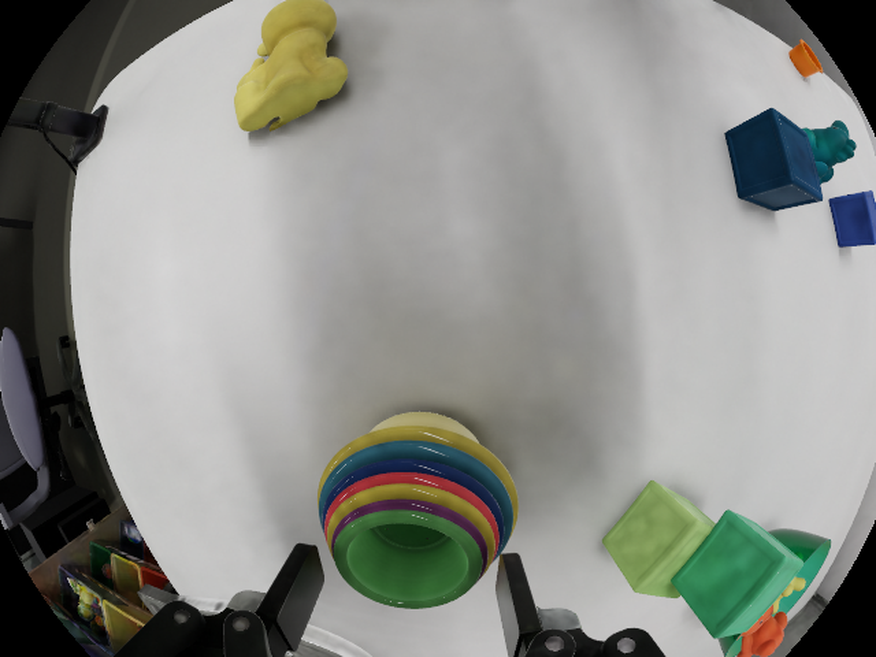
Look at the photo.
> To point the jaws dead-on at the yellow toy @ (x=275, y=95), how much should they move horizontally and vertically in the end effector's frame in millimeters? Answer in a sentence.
The offset is 70 millimetres left and 202 millimetres up.
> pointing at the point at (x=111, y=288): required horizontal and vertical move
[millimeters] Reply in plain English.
233 millimetres left and 111 millimetres up to line up with the point at (x=111, y=288).
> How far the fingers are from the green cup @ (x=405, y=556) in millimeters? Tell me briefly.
Something like 32 millimetres.
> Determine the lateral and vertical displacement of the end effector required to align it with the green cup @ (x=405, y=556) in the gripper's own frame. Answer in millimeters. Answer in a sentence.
To line the gripper up with the green cup @ (x=405, y=556) in its own frame, it should move 3 millimetres left and 21 millimetres down.
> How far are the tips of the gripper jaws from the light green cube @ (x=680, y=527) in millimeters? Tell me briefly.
Close to 148 millimetres.
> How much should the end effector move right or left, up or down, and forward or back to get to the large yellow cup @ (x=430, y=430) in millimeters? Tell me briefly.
Approximately 9 millimetres right, 47 millimetres up and 20 millimetres forward.
